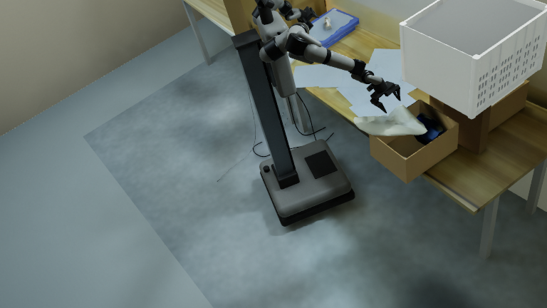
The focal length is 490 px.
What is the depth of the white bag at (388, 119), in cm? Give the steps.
Physical size: about 29.2 cm
Edge pixels: (354, 121), (418, 119)
Size in pixels = sqrt((418 - 354)^2 + (121 - 119)^2) = 64 px
Depth = focal length * physical size / size in pixels = 490 * 29.2 / 64 = 223.6 cm
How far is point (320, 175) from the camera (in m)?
3.016
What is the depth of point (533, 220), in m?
2.728
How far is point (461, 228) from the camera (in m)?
2.794
